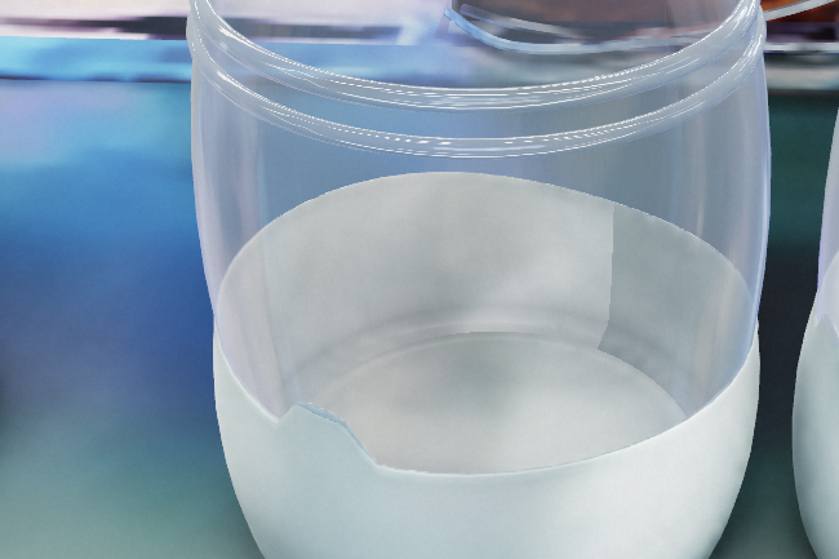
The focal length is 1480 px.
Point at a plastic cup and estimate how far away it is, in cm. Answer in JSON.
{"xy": [376, 98], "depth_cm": 32.1}
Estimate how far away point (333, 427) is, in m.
0.378
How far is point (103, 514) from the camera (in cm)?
46.5
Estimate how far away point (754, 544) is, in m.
0.463
